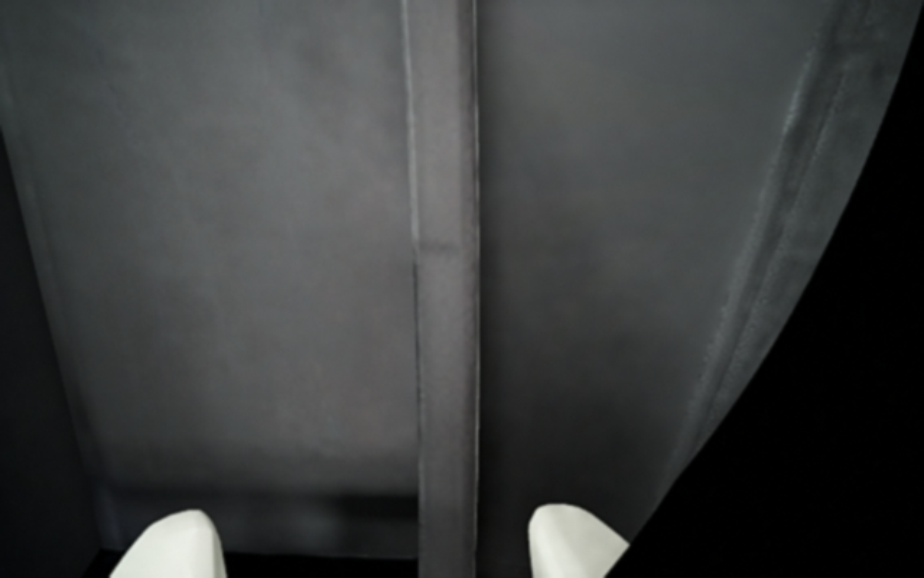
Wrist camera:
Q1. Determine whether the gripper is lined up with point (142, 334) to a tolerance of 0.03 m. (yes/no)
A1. no

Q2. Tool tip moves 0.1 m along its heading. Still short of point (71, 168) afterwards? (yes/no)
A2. no

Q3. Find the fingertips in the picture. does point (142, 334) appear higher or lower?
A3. higher

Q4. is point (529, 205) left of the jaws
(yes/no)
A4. no

